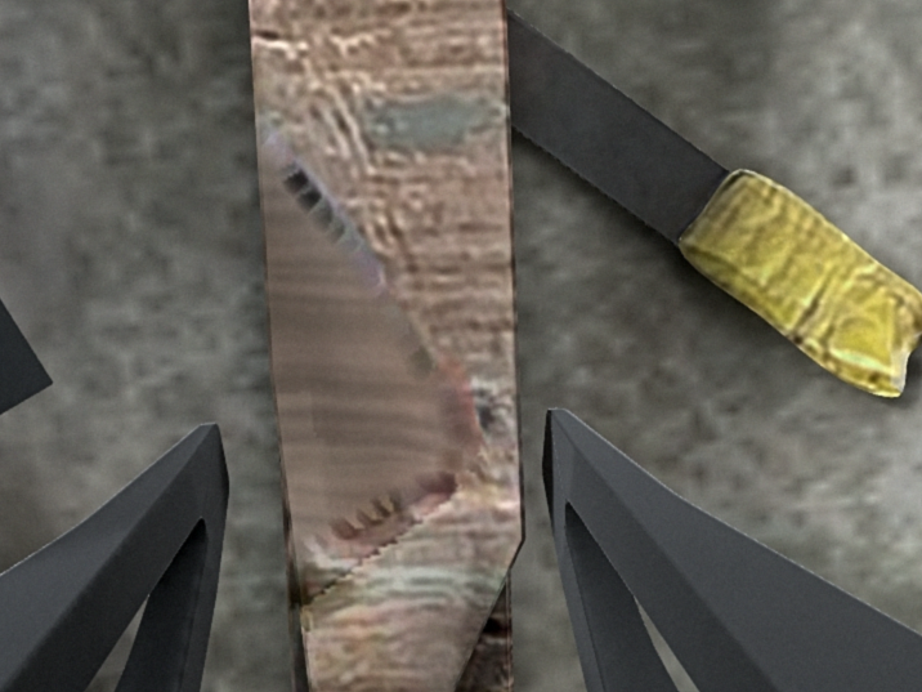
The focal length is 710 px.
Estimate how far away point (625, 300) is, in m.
0.141
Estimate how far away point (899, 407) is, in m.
0.144
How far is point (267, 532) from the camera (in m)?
0.144
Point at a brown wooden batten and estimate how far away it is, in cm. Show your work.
Pixel: (425, 318)
Endpoints: (262, 259), (514, 249)
Apparent size = √((514 − 262)² + (259 − 249)²) = 252 px
True size ≈ 3.8 cm
Distance = focal length × true size / apparent size = 710 × 3.8 / 252 = 10.7 cm
